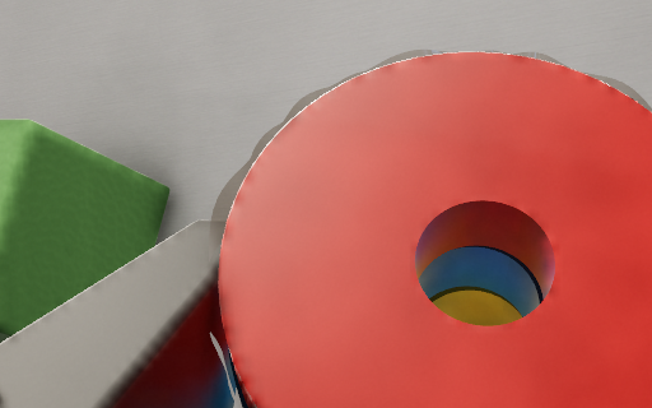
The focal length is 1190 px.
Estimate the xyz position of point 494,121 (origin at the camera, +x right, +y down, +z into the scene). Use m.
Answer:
(0.014, -0.007, 0.100)

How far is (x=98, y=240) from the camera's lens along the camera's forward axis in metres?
0.37

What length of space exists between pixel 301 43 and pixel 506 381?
0.995ft

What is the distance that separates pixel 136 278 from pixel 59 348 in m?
0.01

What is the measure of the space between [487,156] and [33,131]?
0.27 m

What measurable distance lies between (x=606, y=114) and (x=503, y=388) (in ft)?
0.09

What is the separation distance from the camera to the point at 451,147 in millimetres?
99

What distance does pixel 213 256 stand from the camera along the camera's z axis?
0.319 feet

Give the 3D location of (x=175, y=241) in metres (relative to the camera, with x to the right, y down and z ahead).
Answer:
(-0.012, 0.003, 0.101)

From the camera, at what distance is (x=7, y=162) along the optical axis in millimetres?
351

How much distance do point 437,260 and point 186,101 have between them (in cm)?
31.0

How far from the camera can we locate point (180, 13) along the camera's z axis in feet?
1.39

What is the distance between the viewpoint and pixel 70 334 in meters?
0.08

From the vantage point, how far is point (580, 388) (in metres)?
0.09

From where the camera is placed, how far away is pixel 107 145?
42.3 cm

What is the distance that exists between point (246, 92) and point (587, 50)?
0.397 ft

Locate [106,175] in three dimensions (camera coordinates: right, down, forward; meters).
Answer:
(-0.067, -0.009, 0.375)

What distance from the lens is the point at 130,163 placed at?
41.3 cm
